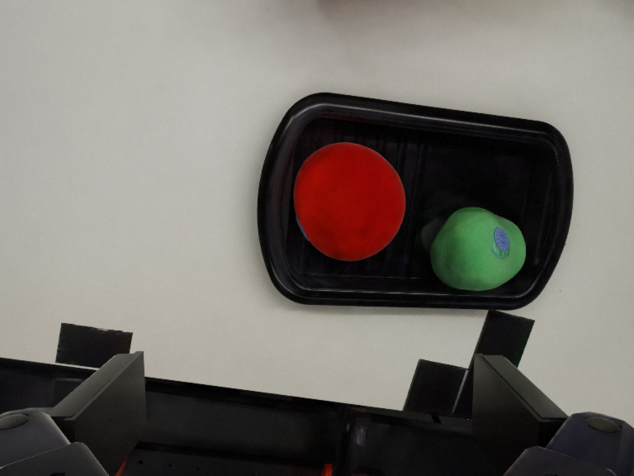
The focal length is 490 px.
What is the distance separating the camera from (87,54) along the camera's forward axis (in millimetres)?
330

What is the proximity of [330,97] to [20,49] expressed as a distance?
0.206m

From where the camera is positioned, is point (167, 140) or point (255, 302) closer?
point (167, 140)

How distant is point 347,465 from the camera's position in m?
0.439

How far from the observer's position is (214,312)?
0.386 meters

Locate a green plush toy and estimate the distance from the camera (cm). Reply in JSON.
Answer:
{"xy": [466, 261], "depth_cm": 35.8}

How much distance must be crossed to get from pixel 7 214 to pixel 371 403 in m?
0.322

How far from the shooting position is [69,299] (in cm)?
36.0

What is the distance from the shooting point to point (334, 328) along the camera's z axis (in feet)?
1.351

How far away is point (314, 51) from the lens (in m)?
0.363

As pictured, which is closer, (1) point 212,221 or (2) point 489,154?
(1) point 212,221

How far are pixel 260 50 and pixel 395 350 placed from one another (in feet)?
0.878

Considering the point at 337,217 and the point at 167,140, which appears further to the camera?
the point at 167,140

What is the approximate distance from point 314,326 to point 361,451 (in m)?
0.129

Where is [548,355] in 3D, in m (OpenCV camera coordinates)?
(0.219, 0.112, 0.467)

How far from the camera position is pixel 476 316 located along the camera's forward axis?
0.440 meters

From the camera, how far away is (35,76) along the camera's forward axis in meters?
0.326

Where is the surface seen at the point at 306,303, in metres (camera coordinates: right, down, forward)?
(-0.008, 0.049, 0.370)

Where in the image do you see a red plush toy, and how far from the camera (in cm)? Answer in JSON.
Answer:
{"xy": [336, 207], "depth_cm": 31.5}
